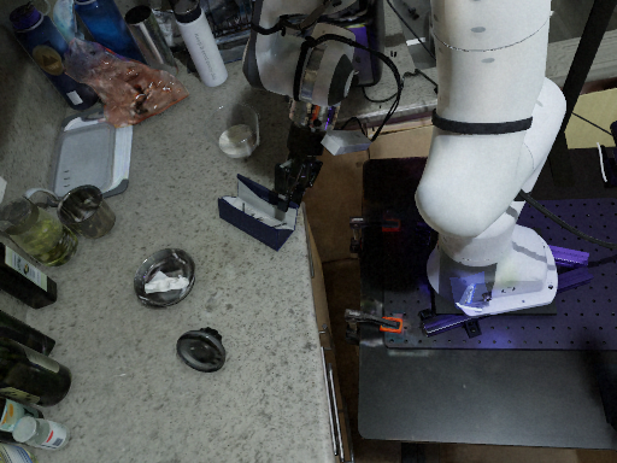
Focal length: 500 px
how far away is the plastic bag @ x=140, y=94 from the white bottle @ x=211, y=60
Answer in metres. -> approx. 0.202 meters
Distance between the spot at x=594, y=362 and the black lid @ x=197, y=351 please
Answer in metres. -> approx. 0.692 meters
The glass pitcher @ x=43, y=242 vs the plastic bag @ x=140, y=94, which is nearer the lens? -> the glass pitcher
How far does the navy glasses case @ x=250, y=188 lie from the point of view of this shot (metres)? -> approx. 1.093 meters
Between the spot at x=582, y=377 and the white bottle @ x=211, y=60, which is further from where the shot was taken? -> the white bottle @ x=211, y=60
Is the black lid @ x=197, y=351 or the dark blue water bottle @ x=41, y=40 the nearer one? -> the black lid
